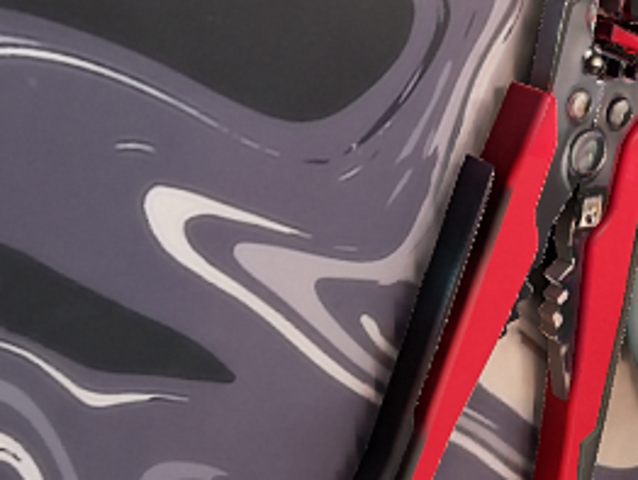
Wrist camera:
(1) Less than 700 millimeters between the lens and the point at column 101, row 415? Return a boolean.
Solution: true
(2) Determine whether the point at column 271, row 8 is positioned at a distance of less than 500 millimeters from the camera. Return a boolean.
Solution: true
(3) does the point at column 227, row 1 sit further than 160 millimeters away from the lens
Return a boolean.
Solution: true
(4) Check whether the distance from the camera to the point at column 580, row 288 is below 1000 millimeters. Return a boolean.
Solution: true
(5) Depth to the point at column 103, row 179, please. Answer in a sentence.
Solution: That's 357 millimeters.
